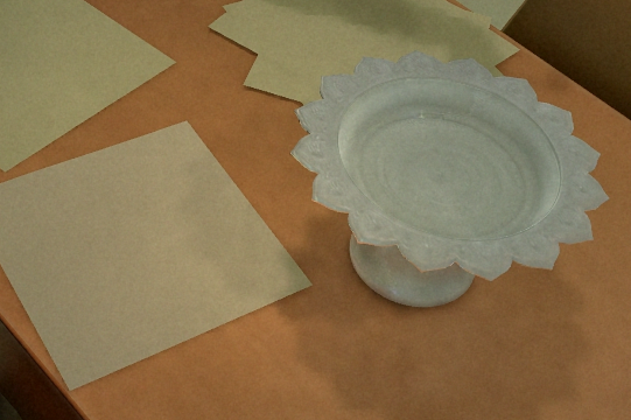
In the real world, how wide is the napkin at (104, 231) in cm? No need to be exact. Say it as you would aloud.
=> Twenty-eight centimetres
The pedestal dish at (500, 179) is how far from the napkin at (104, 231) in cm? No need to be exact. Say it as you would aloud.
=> Forty-two centimetres
